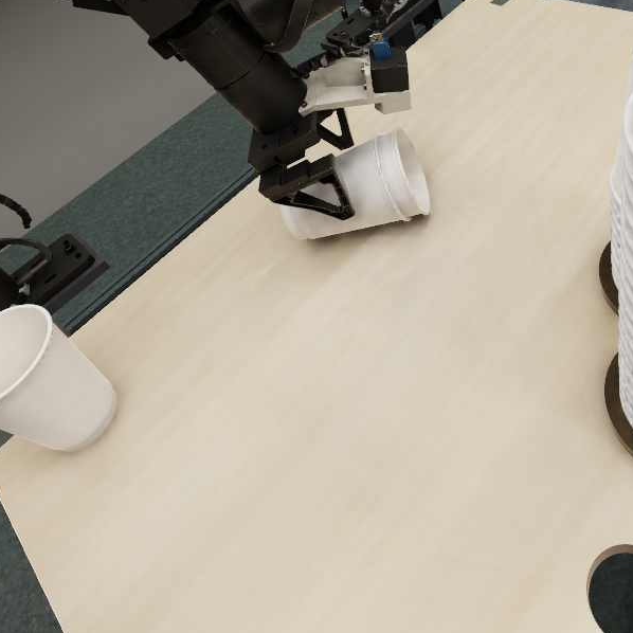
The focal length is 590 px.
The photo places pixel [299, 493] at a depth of 0.47 metres.
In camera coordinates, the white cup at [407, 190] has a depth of 0.51 metres.
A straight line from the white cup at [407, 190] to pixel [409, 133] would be 0.16 metres long.
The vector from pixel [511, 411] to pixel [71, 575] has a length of 0.34 metres.
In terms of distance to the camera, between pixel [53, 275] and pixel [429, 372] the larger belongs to pixel [53, 275].
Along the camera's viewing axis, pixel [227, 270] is 0.63 metres out.
